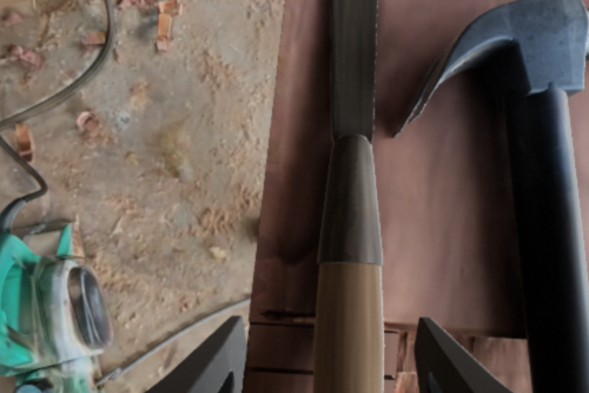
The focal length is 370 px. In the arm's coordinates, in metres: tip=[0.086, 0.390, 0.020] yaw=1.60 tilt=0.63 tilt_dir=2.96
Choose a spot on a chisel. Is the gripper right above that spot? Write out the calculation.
Chisel: pixel (344, 347)
Spot straight below the gripper: (318, 315)
Offset right in the picture ≈ 0.008 m
Offset up in the picture ≈ -0.009 m
Picture right, in the arm's axes = (cos(yaw), sin(yaw)) = (cos(1.60), sin(1.60)) = (-0.029, 1.000)
Picture up, in the arm's axes = (-sin(yaw), cos(yaw)) = (-1.000, -0.029)
Move = offset right × picture right + offset up × picture up = 0.008 × (-0.029, 1.000) + (-0.009) × (-1.000, -0.029) = (0.009, 0.008) m
Goal = tip + move = (0.086, 0.390) + (0.009, 0.008) = (0.095, 0.398) m
Distance to move = √(0.009² + 0.008²) = 0.012 m
Lined up (within 0.02 m)? 0.012 < 0.02, so yes
